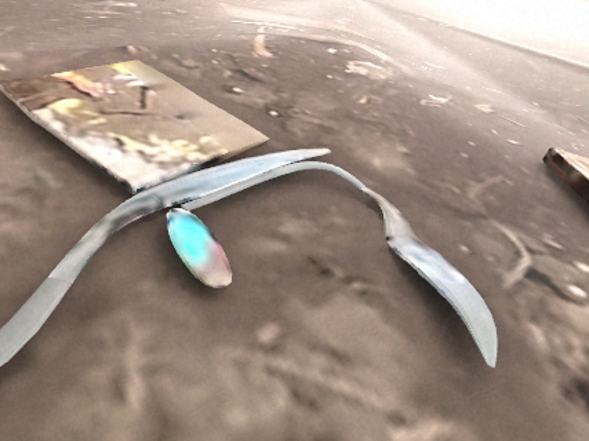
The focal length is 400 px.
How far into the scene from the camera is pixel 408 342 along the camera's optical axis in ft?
0.28

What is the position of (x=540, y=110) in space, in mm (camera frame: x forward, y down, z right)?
(268, -71, 154)

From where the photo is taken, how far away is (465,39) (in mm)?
423

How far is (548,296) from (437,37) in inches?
14.45

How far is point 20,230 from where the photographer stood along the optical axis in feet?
0.27

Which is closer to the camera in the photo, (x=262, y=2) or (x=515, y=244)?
(x=515, y=244)

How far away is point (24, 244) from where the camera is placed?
78mm

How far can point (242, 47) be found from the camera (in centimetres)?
20.1

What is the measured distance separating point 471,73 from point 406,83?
118 millimetres

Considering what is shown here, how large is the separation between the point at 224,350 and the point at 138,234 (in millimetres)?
36

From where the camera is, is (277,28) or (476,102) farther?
(277,28)

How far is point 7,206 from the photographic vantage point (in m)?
0.09

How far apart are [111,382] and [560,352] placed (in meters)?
0.09

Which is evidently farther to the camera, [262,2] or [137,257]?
[262,2]

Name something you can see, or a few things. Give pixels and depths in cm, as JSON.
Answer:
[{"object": "small beige block", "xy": [585, 174], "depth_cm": 16.4}, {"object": "flat rectangular card", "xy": [142, 124], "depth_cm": 12.3}]

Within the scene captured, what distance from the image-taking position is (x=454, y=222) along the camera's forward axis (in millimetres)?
131

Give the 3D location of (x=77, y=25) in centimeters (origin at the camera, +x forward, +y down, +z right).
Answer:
(20.3, -11.0, -12.1)

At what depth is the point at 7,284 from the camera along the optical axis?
0.229 ft
